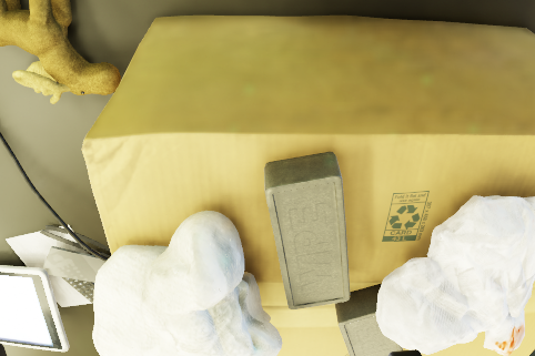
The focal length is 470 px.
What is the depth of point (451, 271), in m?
0.308
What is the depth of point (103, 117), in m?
0.332
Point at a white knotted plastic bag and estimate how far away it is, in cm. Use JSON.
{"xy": [488, 263], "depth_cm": 29.3}
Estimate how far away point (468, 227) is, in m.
0.290
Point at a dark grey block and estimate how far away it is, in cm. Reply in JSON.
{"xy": [301, 192], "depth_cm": 29.2}
